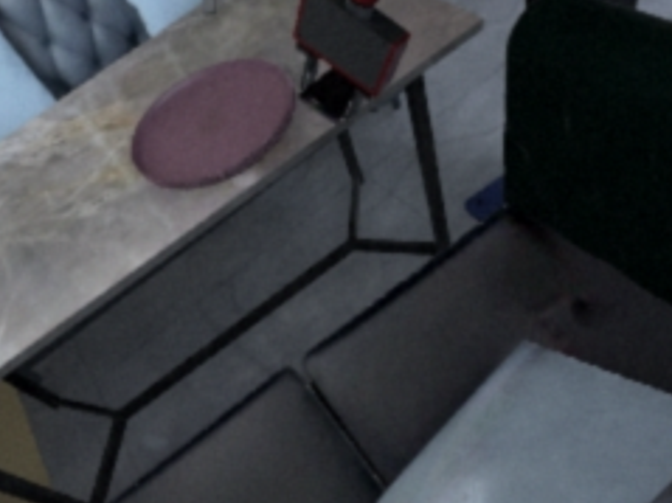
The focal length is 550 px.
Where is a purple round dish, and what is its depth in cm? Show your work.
Location: (209, 119)
Endpoints: (132, 161), (292, 81)
Size in the image = √((292 − 132)² + (161 − 81)²) = 179 px
Actual size ≈ 35.5 cm
Depth = focal length × actual size / size in the image = 550 × 35.5 / 179 = 109.1 cm
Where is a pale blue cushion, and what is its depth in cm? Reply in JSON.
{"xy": [501, 493], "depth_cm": 71.2}
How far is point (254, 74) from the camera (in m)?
1.145
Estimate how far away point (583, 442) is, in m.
0.694
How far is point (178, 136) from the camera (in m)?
1.116
